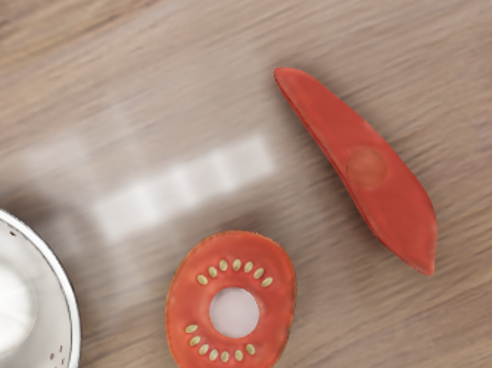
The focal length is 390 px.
In reality, the long thin red vegetable at (410,218) is 2.2 cm wide.
Taking its longest dimension, the long thin red vegetable at (410,218) measures about 9.0 cm.
The distance between the lens and the long thin red vegetable at (410,218) is 15.3 cm.
